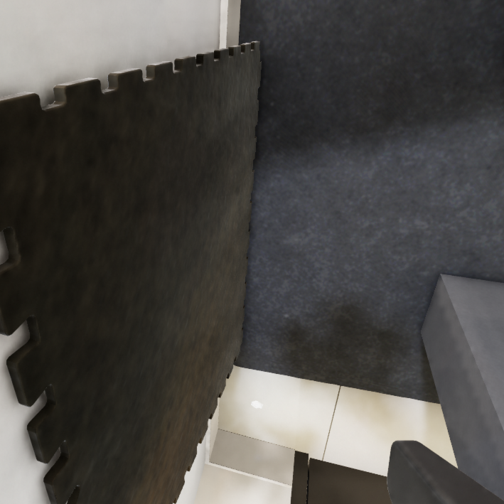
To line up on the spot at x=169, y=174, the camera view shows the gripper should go up.
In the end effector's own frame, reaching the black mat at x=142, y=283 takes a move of 0.051 metres left, 0.081 metres down and 0.300 metres forward.
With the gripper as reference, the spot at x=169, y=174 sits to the left.
